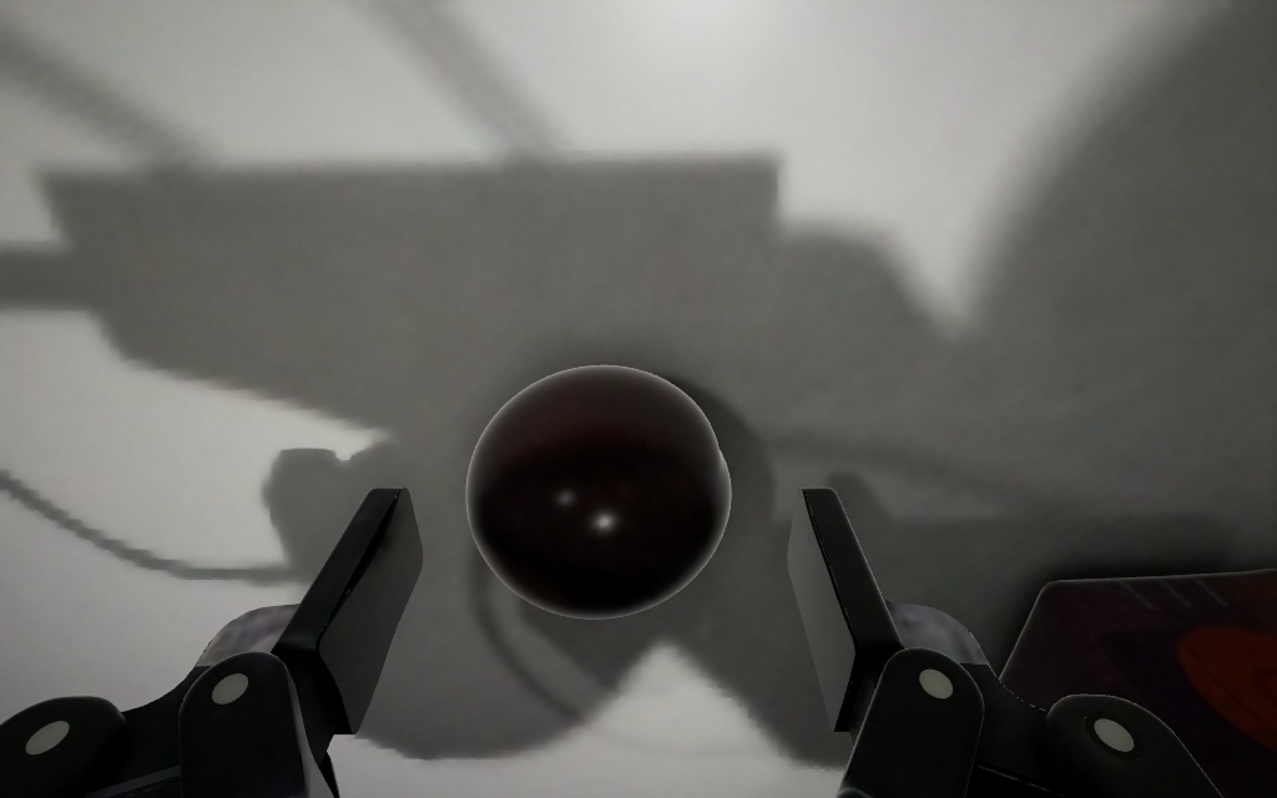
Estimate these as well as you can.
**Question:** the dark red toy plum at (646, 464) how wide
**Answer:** Around 49 mm, I'd say.

